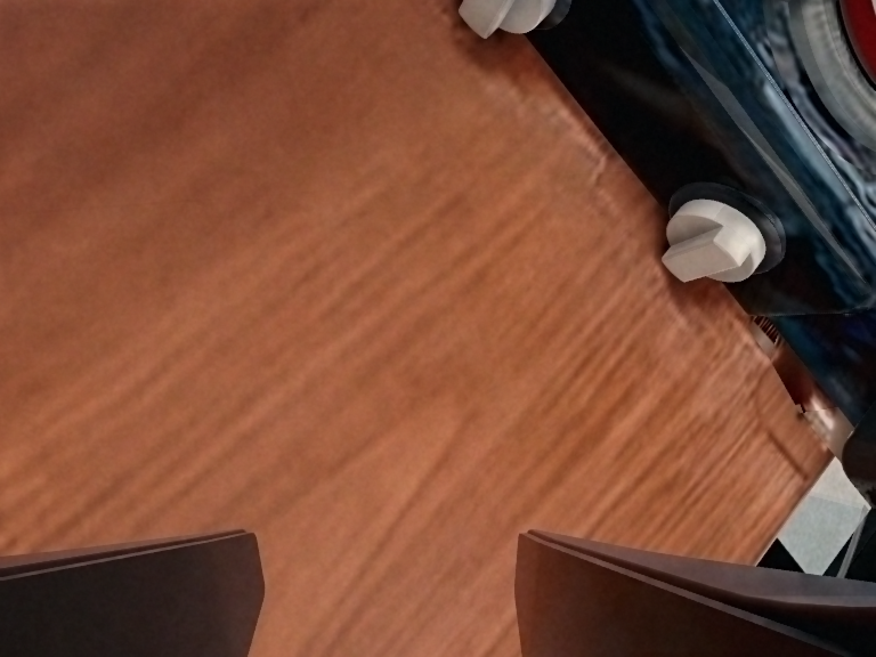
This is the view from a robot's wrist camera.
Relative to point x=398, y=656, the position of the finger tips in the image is higher.
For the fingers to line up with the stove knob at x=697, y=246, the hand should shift 3.1 inches to the right.
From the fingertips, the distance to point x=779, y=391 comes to 7.0 inches.
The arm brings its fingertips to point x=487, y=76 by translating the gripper 0.8 inches to the right, 1.8 inches up and 5.1 inches forward.
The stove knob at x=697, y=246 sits 7.2 inches from the camera.
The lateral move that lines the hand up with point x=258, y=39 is 1.5 inches to the left.
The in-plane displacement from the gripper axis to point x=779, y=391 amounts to 4.8 inches to the right and 2.0 inches down.
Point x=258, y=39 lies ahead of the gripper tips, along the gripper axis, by 4.4 inches.
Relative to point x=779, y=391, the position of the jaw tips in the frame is lower.
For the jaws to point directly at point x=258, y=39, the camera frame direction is up.
